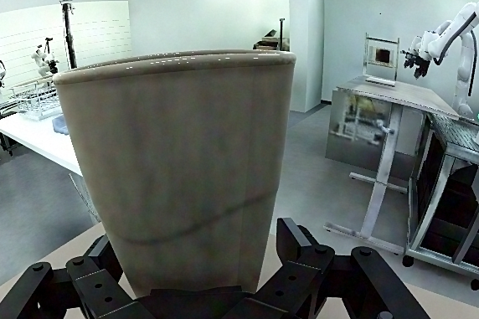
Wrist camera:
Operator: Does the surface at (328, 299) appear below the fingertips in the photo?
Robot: Yes.
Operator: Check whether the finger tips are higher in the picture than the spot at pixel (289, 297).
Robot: Yes.
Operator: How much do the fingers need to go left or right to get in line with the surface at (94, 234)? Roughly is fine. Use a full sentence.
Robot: Lining my fingers up with the surface at (94, 234) takes a sideways move of 11 centimetres left.
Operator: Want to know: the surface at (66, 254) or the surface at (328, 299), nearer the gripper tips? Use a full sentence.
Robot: Among the surface at (66, 254) and the surface at (328, 299), the end effector's fingertips are closer to the surface at (328, 299).
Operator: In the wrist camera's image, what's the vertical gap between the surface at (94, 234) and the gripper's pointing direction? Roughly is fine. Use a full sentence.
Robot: In the eye-in-hand camera, the up/down gap between the gripper's aim and the surface at (94, 234) is 5 centimetres down.
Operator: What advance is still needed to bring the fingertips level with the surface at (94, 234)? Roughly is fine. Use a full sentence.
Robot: The surface at (94, 234) lies ahead of the gripper tips, along the gripper axis, by 9 centimetres.
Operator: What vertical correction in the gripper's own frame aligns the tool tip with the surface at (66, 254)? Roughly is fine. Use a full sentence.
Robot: The TCP, moving up or down in the gripper frame to center on the surface at (66, 254), needs to go 5 centimetres down.
